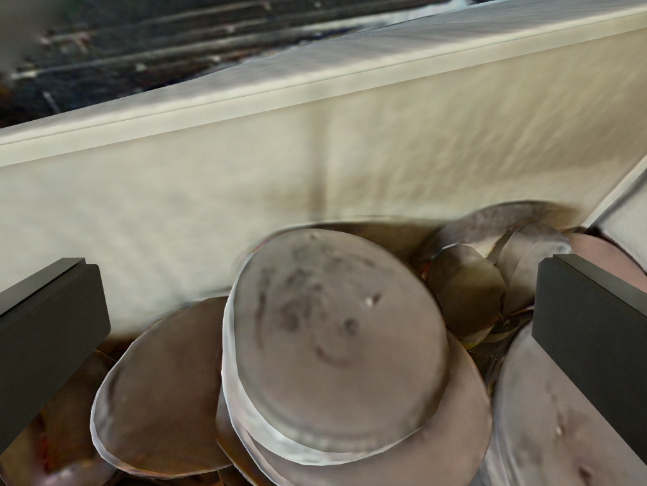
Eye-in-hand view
> Where along the depth axis is the large wooden disc at (x=342, y=362), counting from the camera in centimetres?
10.4
> Depth of point (x=616, y=204) from the viewer in centimetres?
20.6
> Camera-to-point (x=304, y=347) range in centimetres?
10.4
> How far is it from point (x=490, y=218) over to the large wooden disc at (x=342, y=362) in centimetres?
10.1
> what depth is point (x=490, y=218) at
Measure in centimetres.
17.1
> If I'm looking through this camera, how far away is point (x=463, y=446) in centimetres?
11.5
